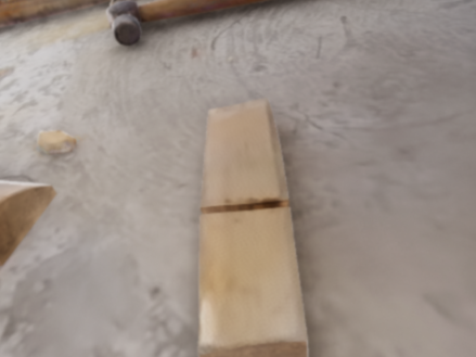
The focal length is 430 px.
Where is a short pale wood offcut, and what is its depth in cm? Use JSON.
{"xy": [271, 341], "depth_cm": 14.0}
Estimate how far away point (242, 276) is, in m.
0.165
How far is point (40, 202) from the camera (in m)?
0.243
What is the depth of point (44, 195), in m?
0.246
